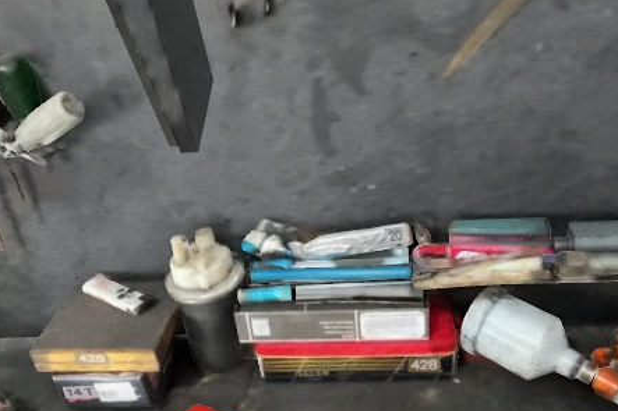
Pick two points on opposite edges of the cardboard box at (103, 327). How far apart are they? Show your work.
Physical size ≈ 11.3 cm
Opposite edges: (46, 327), (174, 327)
Size in pixels = 174 − 46 = 128 px
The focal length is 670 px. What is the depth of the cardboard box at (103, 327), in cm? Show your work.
Depth = focal length × physical size / size in pixels = 670 × 11.3 / 128 = 59.1 cm
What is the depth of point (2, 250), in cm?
59.3
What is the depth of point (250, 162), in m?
0.532
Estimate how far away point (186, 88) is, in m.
0.135
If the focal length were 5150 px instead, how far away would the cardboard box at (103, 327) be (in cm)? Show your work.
Depth = focal length × physical size / size in pixels = 5150 × 11.3 / 128 = 454.6 cm
